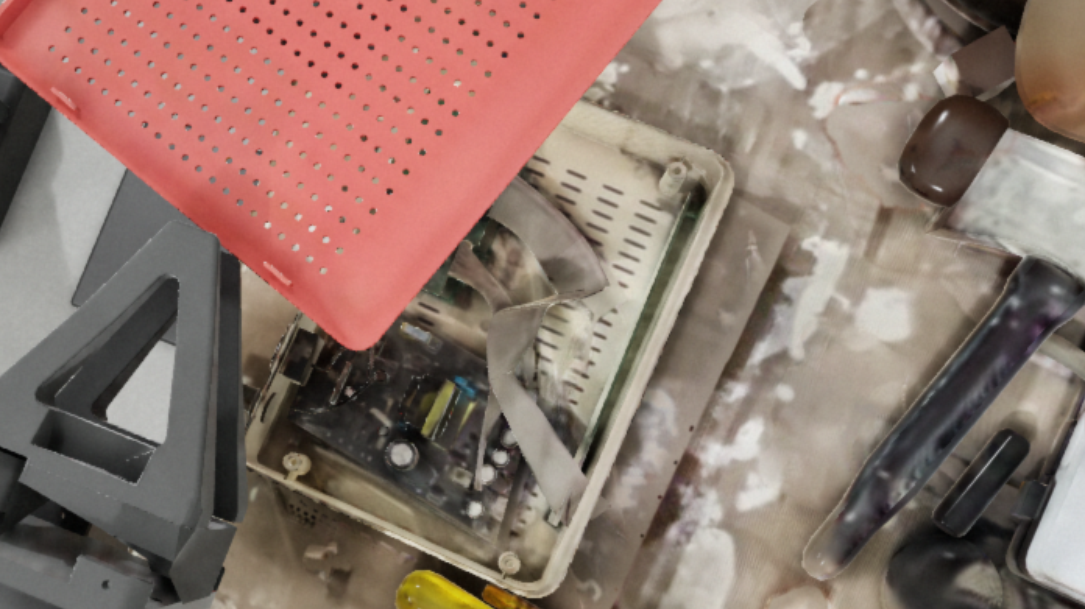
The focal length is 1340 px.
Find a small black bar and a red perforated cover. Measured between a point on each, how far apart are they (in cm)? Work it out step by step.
Small black bar: pixel (970, 491), depth ≈ 57.6 cm
Red perforated cover: pixel (312, 5), depth ≈ 38.6 cm
Gap across the image ≈ 31.8 cm
Depth gap = 57.6 - 38.6 = 19.0 cm
Total distance = √(gap across the image² + depth gap²) = √(31.8² + 19.0²) = 37.0 cm
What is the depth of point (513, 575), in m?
0.60
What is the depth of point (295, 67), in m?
0.38
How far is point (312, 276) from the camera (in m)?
0.38
